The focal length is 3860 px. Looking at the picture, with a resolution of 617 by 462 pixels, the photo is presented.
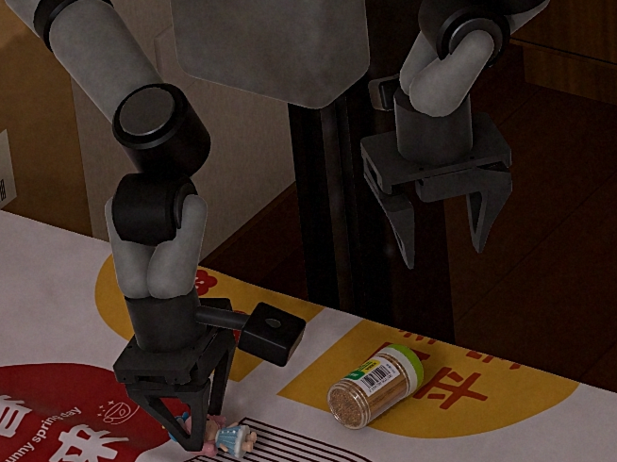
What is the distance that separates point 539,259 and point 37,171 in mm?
951

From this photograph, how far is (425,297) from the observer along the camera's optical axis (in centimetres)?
373.0

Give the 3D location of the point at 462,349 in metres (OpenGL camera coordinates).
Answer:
(0.128, -0.098, -3.203)

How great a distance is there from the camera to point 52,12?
10.212 feet

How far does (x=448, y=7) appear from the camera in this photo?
2.844m

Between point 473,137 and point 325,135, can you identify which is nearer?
point 473,137

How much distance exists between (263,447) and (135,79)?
0.318 meters

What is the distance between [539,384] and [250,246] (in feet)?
5.047

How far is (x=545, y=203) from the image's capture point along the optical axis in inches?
188.57

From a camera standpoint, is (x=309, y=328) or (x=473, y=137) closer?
(x=473, y=137)

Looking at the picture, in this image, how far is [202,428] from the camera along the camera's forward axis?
3065 millimetres

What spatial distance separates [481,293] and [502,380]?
147.5 cm

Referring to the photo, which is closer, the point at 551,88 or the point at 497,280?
the point at 497,280

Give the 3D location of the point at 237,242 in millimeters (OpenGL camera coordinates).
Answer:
(-86, -14, -4635)

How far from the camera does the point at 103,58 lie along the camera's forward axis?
3.065 meters

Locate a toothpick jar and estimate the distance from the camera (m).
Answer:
(372, 383), 3.105 m

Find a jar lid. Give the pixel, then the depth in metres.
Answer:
[417,371], 3.132 metres

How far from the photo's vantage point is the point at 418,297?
12.203 feet

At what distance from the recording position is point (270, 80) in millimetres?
3442
